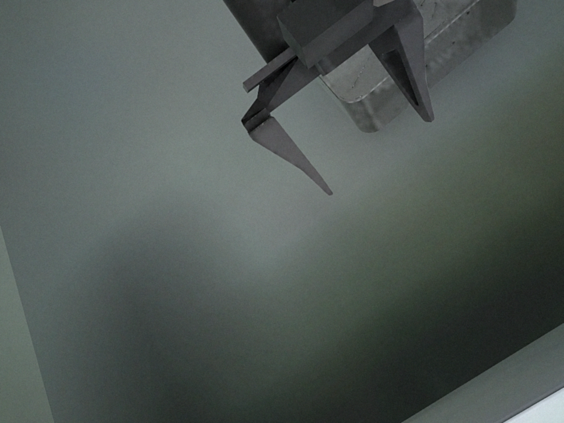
[request] What depth would a depth sensor at the camera report for the spot at pixel (12, 408)? I need it in m. Round it. Leave out the unit.
[reply] 1.5
[request] The spot at pixel (1, 275) is how far from the spot at pixel (366, 120)? I need it in m. Round it. Leave out the unit.
[reply] 1.5
[request] Between the spot at pixel (12, 408) and the spot at pixel (324, 52), how far is it? I need it in m. Round it. Leave out the unit.
[reply] 1.7
[request] What is the distance between the camera and the spot at pixel (381, 40)? I need it in m. Round it. Leave out the unit.
[reply] 0.3
[request] What depth does the camera see the spot at pixel (0, 389) at? I need it in m. Round it. Leave out the unit.
[reply] 1.5
[request] How far is the spot at pixel (366, 120) from me, looking through this camera? I need it in m. Round it. Leave out the unit.
[reply] 1.2
[request] How much distance separates the camera from the spot at pixel (1, 275)? I need it in m. Round it. Leave out the unit.
[reply] 1.8
